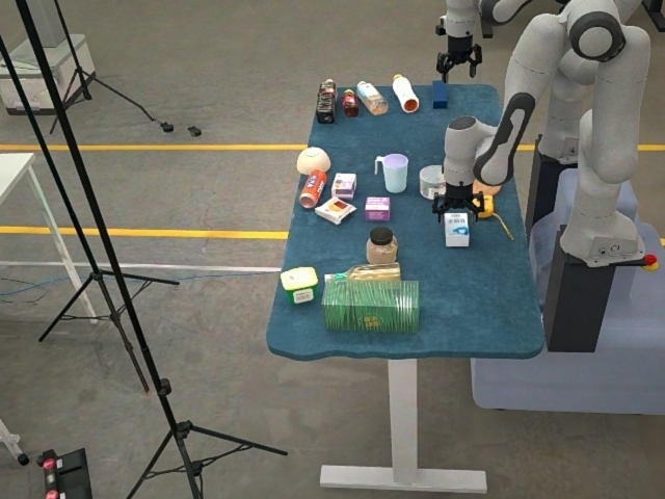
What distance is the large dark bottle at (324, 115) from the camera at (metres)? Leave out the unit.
2.54
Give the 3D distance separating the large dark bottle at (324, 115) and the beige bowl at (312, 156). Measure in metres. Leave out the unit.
0.29
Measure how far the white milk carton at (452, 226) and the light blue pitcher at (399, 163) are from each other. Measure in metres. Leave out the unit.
0.33
